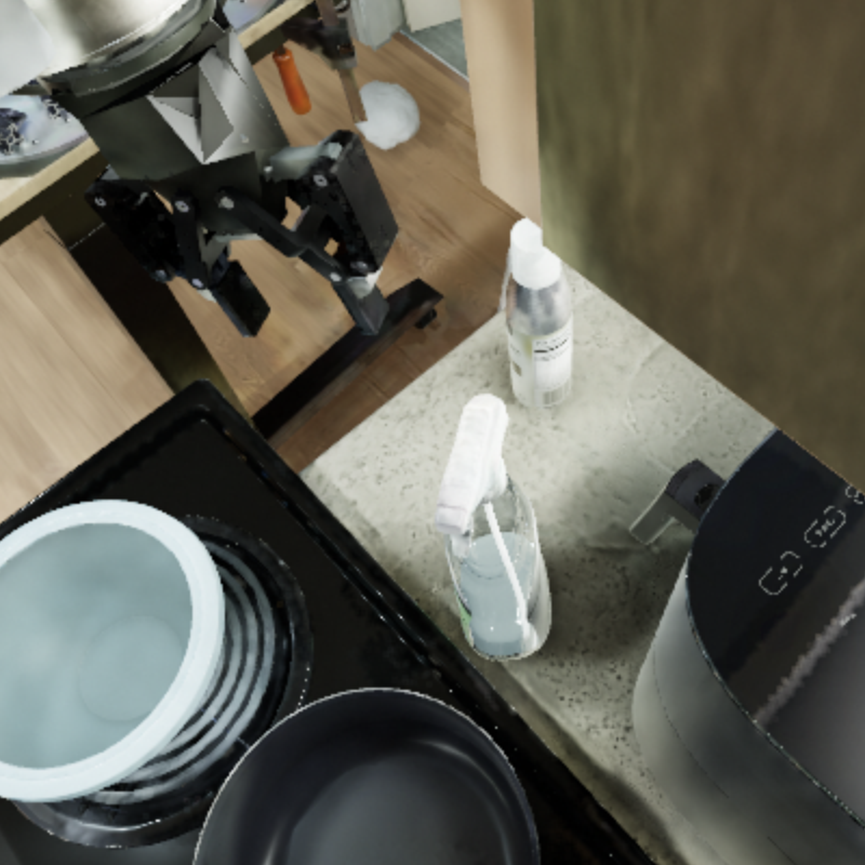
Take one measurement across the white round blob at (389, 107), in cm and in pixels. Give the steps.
Actual size ≈ 15.7 cm
Endpoints: (384, 148), (392, 84)
Apparent size = √((392 - 384)² + (148 - 84)²) = 64 px
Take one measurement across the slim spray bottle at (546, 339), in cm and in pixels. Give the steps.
Actual size ≈ 5.0 cm
Endpoints: (508, 343), (570, 338)
Apparent size = √((570 - 508)² + (343 - 338)²) = 62 px
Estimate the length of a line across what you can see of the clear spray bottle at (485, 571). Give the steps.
Actual size ≈ 6.2 cm
Endpoints: (452, 578), (542, 559)
Apparent size = √((542 - 452)² + (578 - 559)²) = 92 px
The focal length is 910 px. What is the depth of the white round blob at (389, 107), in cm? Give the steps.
Distance = focal length × actual size / apparent size = 910 × 15.7 / 64 = 223.2 cm
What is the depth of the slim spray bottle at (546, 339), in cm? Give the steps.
Distance = focal length × actual size / apparent size = 910 × 5.0 / 62 = 73.4 cm
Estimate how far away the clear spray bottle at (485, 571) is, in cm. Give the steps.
Distance = focal length × actual size / apparent size = 910 × 6.2 / 92 = 61.3 cm
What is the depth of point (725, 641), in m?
0.408
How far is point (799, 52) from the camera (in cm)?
8.5
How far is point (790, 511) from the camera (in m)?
0.439
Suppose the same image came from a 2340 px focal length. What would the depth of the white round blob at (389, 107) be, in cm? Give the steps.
Distance = focal length × actual size / apparent size = 2340 × 15.7 / 64 = 574.0 cm
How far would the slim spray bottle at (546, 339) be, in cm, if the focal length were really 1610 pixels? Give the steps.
Distance = focal length × actual size / apparent size = 1610 × 5.0 / 62 = 129.8 cm
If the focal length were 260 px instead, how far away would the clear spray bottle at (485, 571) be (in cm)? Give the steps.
Distance = focal length × actual size / apparent size = 260 × 6.2 / 92 = 17.5 cm
